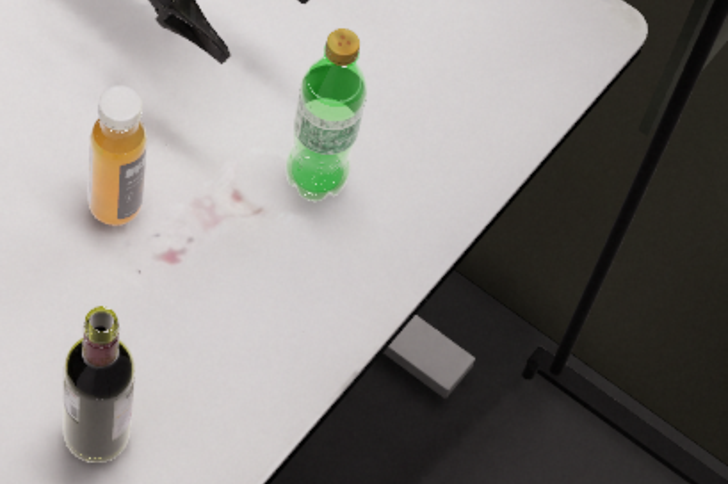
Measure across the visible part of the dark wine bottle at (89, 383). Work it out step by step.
Actual size: about 5.9 cm
Edges: (64, 382), (133, 386)
Size in pixels = sqrt((133 - 64)^2 + (386 - 382)^2) = 69 px
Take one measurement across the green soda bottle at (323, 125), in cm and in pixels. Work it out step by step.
Actual size: about 6.0 cm
Edges: (294, 119), (357, 132)
Size in pixels = sqrt((357 - 294)^2 + (132 - 119)^2) = 64 px
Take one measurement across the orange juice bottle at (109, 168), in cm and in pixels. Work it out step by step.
Actual size: about 5.3 cm
Edges: (89, 167), (145, 171)
Size in pixels = sqrt((145 - 89)^2 + (171 - 167)^2) = 56 px
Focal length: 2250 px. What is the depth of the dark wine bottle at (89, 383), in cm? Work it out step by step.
Depth = focal length * actual size / size in pixels = 2250 * 5.9 / 69 = 192.4 cm
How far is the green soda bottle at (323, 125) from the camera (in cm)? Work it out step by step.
Depth = focal length * actual size / size in pixels = 2250 * 6.0 / 64 = 210.9 cm
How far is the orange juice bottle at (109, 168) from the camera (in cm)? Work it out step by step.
Depth = focal length * actual size / size in pixels = 2250 * 5.3 / 56 = 212.9 cm
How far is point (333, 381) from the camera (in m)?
2.088
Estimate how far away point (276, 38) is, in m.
2.285
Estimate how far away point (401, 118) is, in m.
2.241
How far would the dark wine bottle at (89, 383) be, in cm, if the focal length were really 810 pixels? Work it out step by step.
Depth = focal length * actual size / size in pixels = 810 * 5.9 / 69 = 69.3 cm
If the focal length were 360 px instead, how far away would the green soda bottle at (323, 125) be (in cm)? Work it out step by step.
Depth = focal length * actual size / size in pixels = 360 * 6.0 / 64 = 33.8 cm
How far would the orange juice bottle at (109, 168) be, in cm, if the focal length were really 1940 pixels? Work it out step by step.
Depth = focal length * actual size / size in pixels = 1940 * 5.3 / 56 = 183.6 cm
